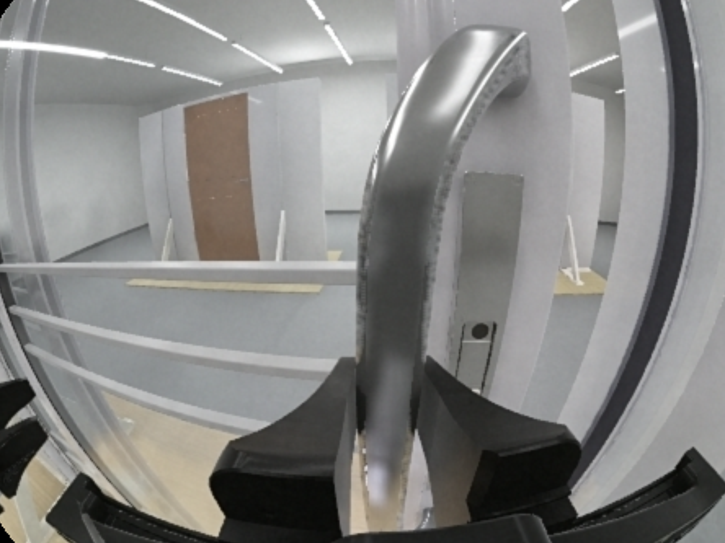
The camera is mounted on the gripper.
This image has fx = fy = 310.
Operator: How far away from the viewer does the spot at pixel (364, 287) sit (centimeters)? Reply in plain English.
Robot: It's roughly 7.8 centimetres from the lens.
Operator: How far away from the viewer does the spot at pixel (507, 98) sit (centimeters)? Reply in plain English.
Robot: It's roughly 10.6 centimetres from the lens.
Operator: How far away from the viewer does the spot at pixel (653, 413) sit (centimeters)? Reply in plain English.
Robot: It's roughly 14.6 centimetres from the lens.
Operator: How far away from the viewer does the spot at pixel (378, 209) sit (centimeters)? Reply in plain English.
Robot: It's roughly 7.1 centimetres from the lens.
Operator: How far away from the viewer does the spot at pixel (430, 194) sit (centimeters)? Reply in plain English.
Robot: It's roughly 6.9 centimetres from the lens.
